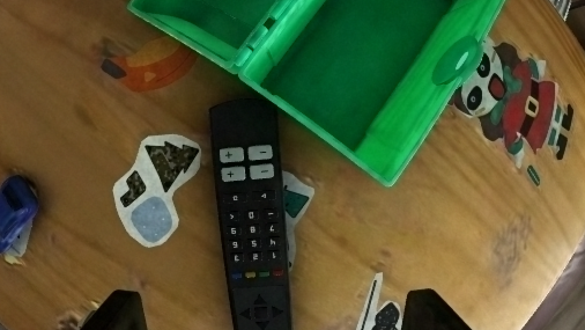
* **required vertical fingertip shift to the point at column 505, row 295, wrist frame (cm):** down 8
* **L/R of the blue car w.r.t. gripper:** left
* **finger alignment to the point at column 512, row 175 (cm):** right 17 and up 2
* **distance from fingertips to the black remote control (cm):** 10
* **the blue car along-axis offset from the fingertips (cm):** 9
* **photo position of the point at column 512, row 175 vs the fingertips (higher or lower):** higher
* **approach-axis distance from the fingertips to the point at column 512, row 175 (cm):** 12
